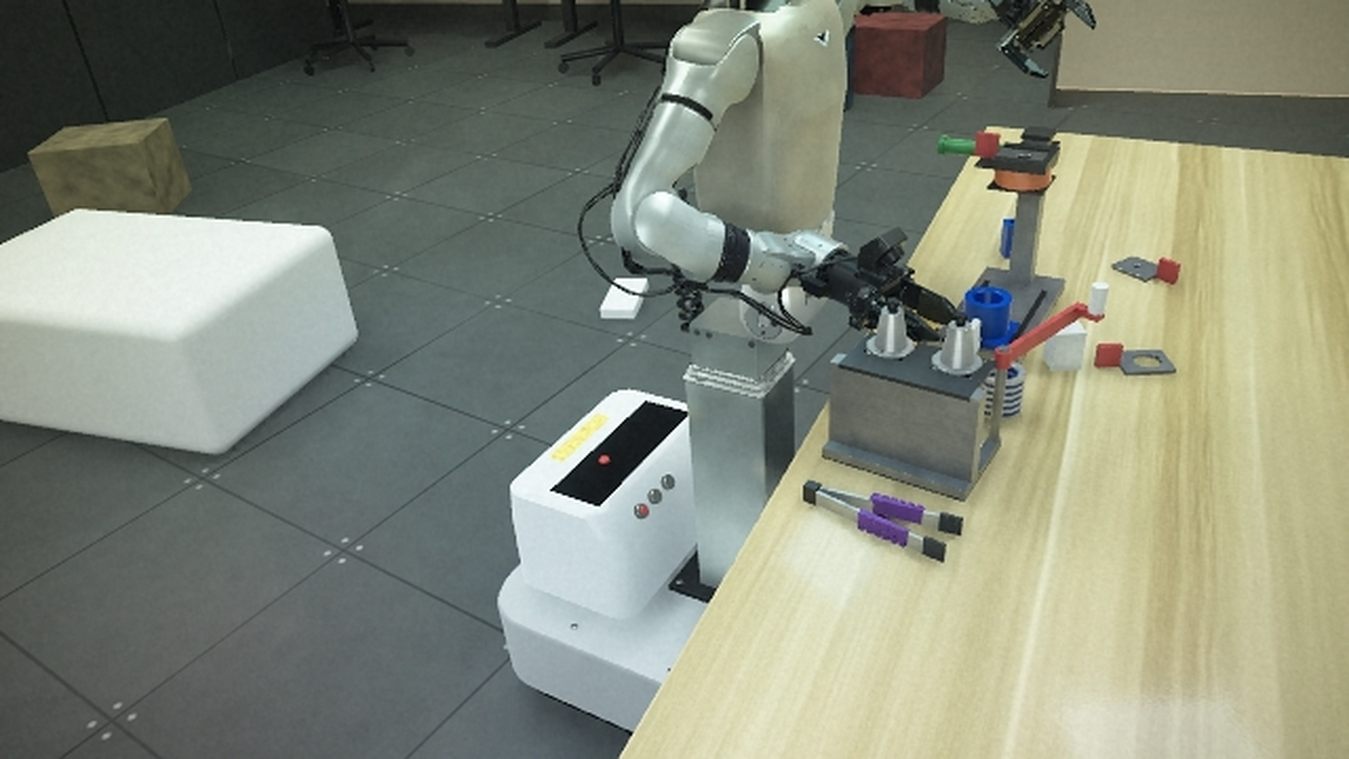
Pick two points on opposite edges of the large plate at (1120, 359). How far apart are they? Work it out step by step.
Actual span ~ 8.1 cm
Edge pixels: (1096, 355), (1176, 367)
Apparent span = sqrt((1176 - 1096)**2 + (367 - 355)**2) = 81 px
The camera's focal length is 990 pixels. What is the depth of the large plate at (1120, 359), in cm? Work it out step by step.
Distance = focal length * actual span / apparent span = 990 * 8.1 / 81 = 99.0 cm
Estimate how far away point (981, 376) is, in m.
0.87
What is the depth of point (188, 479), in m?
2.29
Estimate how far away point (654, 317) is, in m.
2.82
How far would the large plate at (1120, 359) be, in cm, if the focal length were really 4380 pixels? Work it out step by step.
Distance = focal length * actual span / apparent span = 4380 * 8.1 / 81 = 438.0 cm
